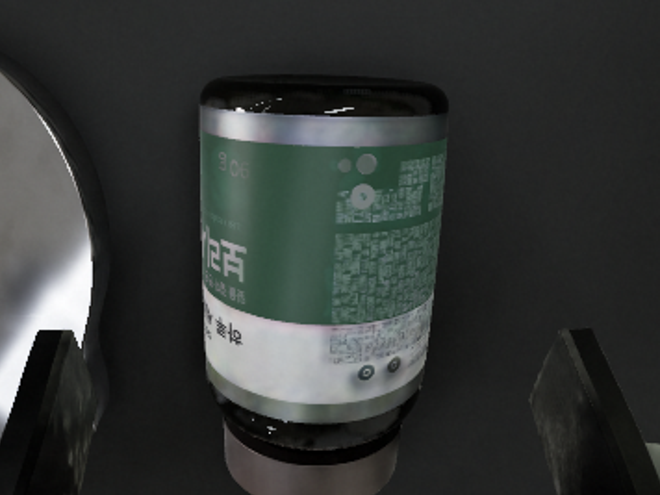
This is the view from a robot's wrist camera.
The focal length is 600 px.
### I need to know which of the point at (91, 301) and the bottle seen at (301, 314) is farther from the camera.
point at (91, 301)

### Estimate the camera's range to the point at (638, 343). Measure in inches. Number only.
8.7

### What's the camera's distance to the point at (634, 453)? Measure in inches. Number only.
3.2

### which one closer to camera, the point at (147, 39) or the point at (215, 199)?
point at (215, 199)

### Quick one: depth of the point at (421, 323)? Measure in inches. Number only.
6.0

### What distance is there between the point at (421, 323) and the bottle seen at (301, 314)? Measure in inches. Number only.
1.4

